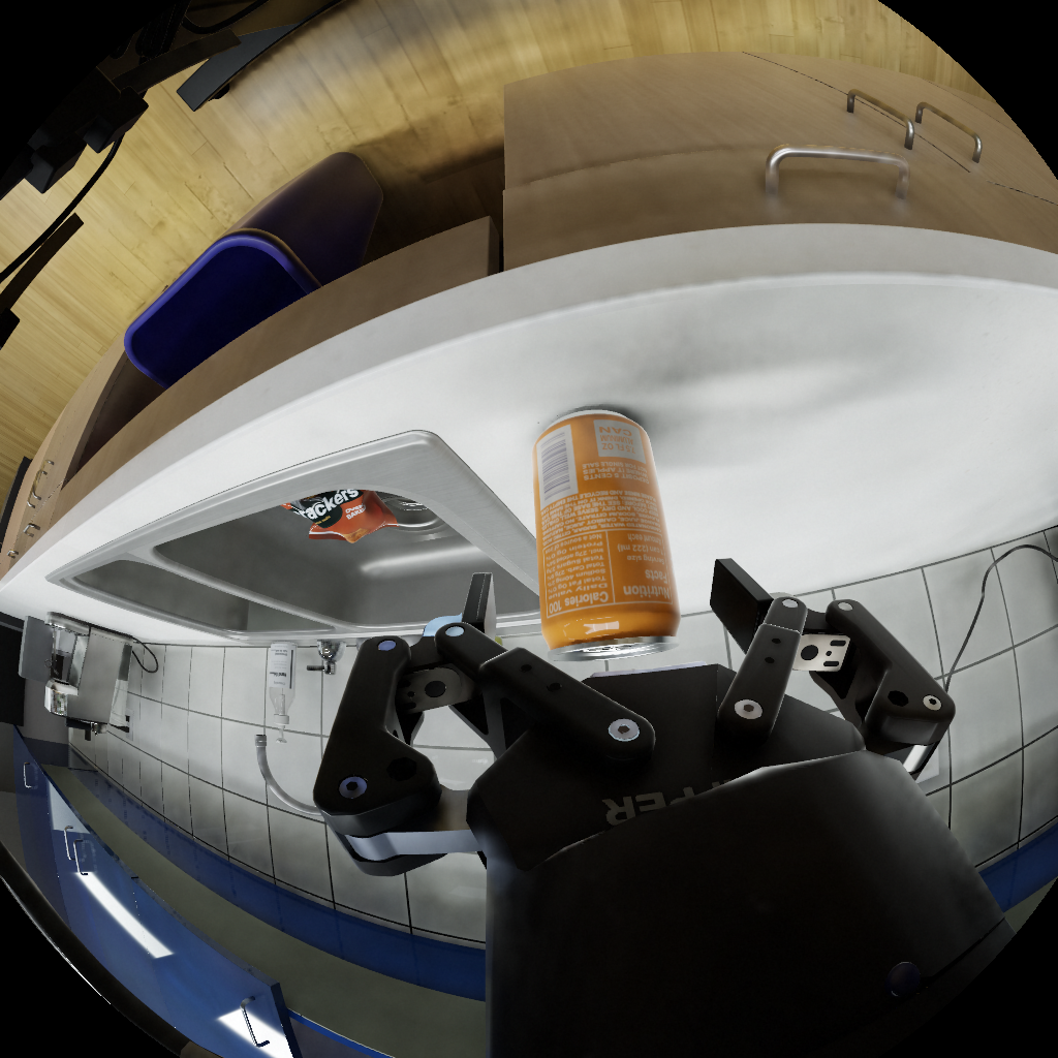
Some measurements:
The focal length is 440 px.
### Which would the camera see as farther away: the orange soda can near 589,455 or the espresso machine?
That's the espresso machine.

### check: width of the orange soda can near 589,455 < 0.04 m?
no

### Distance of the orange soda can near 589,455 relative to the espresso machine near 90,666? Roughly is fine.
Somewhere around 1.52 m.

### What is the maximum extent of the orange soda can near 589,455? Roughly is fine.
It's 0.11 m long.

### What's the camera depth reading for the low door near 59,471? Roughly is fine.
I'd say 0.55 m.

